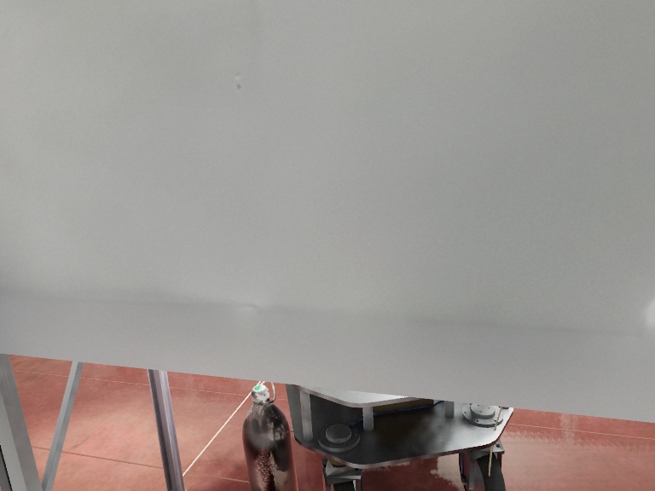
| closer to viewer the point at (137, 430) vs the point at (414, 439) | the point at (414, 439) |
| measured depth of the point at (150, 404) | 1.75 m |
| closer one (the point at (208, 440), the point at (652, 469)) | the point at (652, 469) |
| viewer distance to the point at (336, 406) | 1.21 m |
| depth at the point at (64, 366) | 2.07 m |
